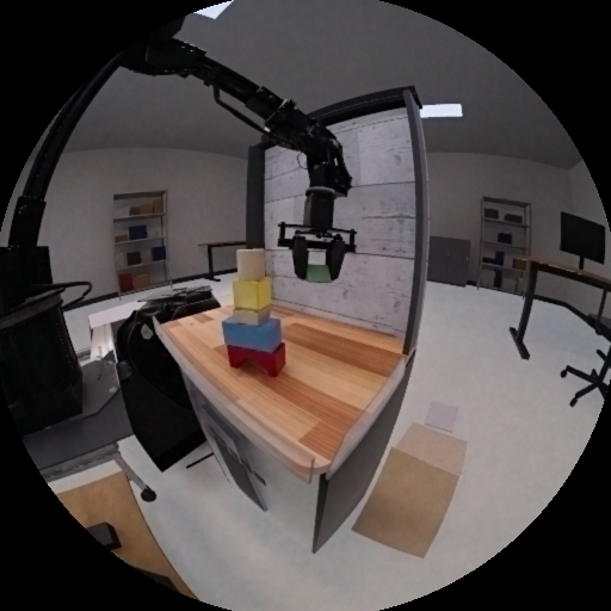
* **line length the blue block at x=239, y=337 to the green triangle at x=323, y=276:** 121 millimetres
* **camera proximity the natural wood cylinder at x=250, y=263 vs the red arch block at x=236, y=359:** the natural wood cylinder
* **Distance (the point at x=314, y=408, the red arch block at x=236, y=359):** 105 millimetres
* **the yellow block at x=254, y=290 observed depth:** 202 millimetres
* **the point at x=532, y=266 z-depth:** 998 millimetres
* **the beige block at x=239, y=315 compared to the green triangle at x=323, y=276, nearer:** the beige block
